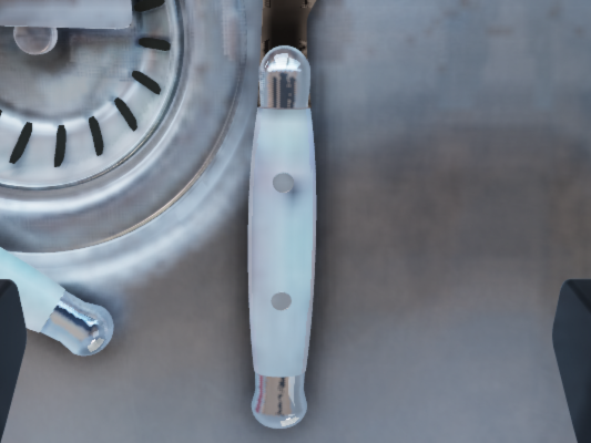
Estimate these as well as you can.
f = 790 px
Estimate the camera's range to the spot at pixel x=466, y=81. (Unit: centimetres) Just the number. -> 19.3
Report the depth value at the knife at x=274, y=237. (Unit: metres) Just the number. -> 0.195
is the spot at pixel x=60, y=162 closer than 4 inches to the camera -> No.
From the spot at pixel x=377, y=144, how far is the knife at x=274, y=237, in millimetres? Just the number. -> 35
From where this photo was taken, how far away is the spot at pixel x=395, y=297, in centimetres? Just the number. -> 20.9
